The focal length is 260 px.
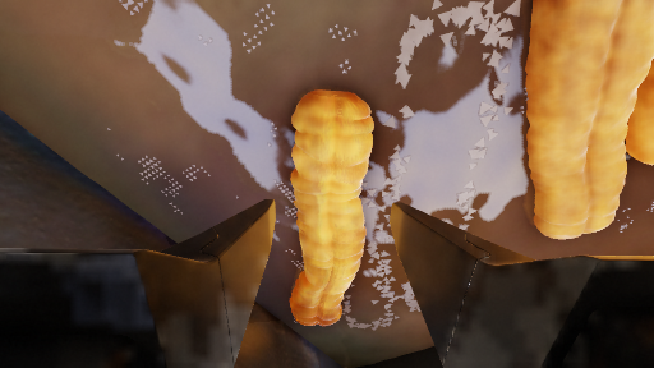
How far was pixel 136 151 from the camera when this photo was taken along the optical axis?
0.467 feet

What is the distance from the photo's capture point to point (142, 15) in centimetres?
10.9

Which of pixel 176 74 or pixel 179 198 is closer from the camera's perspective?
pixel 176 74

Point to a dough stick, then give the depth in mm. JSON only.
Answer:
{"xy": [321, 207], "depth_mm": 156}

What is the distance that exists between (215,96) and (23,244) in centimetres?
10.7

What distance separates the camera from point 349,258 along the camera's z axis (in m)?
0.176

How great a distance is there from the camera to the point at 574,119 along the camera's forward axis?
121mm

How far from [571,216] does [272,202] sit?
0.178 m

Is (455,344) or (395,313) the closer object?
(455,344)

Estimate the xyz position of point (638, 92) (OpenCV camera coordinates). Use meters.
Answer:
(0.158, -0.046, 0.130)

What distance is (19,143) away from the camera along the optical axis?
0.425 ft

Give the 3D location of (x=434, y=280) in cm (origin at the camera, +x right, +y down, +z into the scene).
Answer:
(3.2, 2.9, 7.7)

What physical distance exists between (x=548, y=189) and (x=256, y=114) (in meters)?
0.176

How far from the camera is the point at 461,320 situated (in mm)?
66

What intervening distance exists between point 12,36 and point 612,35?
0.827 feet

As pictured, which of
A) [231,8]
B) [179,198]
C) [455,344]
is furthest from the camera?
[179,198]

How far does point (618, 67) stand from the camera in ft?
0.362

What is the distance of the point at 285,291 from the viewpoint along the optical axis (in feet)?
0.722
